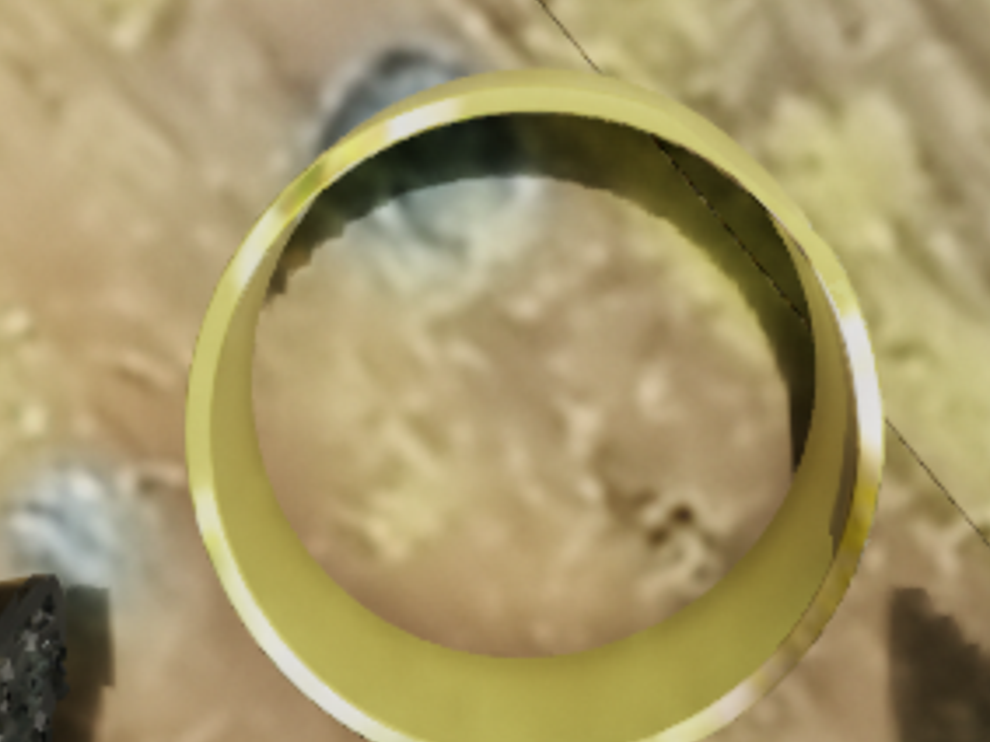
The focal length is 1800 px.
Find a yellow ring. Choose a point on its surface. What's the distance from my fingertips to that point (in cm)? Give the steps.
Where the fingertips would meet: at (532, 487), depth ≈ 13.6 cm
Yellow ring: at (725, 631), depth ≈ 14.3 cm
Ahead = object depth − fingertip depth = 14.3 − 13.6 = 0.7 cm
Right of the fingertips ≈ 1.5 cm
Down from the fingertips ≈ 1.3 cm
Distance = √(ahead² + right² + down²) = √(0.7² + 1.5² + 1.3²) = 2.1 cm
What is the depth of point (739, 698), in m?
0.132
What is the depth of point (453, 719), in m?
0.138
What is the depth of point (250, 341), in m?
0.146
